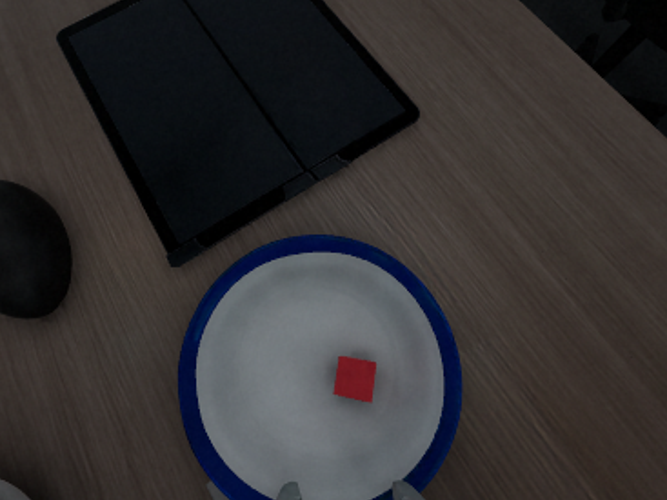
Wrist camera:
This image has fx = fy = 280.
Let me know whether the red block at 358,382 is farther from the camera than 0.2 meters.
no
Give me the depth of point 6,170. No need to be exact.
0.20 meters
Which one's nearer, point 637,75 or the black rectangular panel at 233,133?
the black rectangular panel at 233,133
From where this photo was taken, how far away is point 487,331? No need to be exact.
0.18 meters
